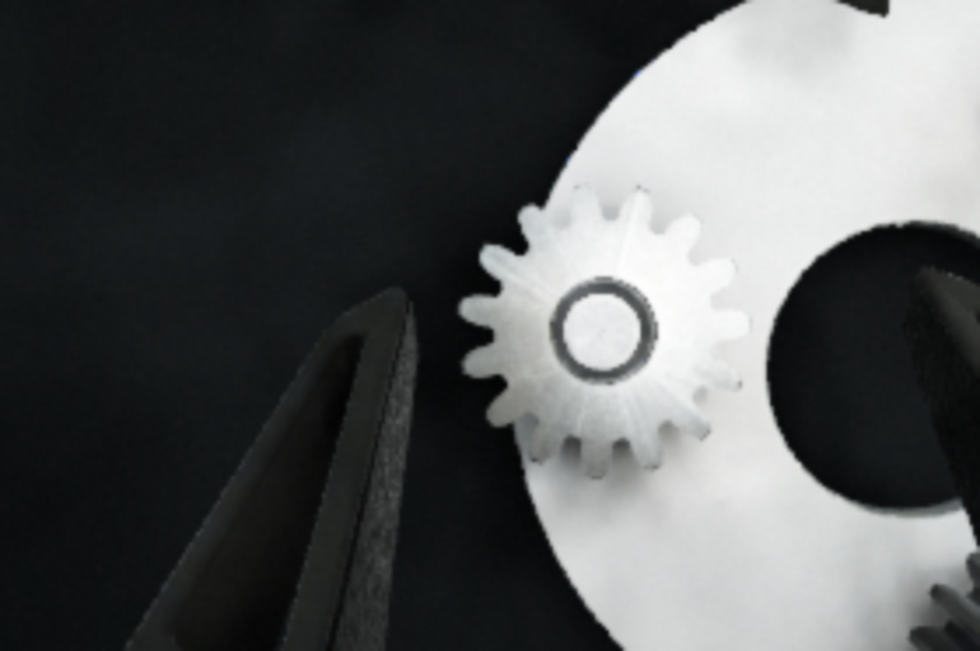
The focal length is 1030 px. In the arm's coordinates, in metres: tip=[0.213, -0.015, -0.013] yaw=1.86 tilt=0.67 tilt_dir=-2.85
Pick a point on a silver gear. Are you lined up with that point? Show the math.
Silver gear: at (589, 260)
Going straight down, the gripper lands at: (650, 301)
Offset right in the image ≈ -0.008 m
Offset up in the image ≈ 0.007 m
Image right, in the arm's axes = (cos(yaw), sin(yaw)) = (cos(1.86), sin(1.86)) = (-0.285, 0.958)
Image up, in the arm's axes = (-sin(yaw), cos(yaw)) = (-0.958, -0.285)
Move = offset right × image right + offset up × image up = -0.008 × (-0.285, 0.958) + 0.007 × (-0.958, -0.285) = (-0.004, -0.010) m
Goal = tip + move = (0.213, -0.015) + (-0.004, -0.010) = (0.209, -0.025) m
Length of the move = √((-0.004)² + (-0.010)²) = 0.011 m
Lined up (within 0.02 m)? 0.011 < 0.02, so yes
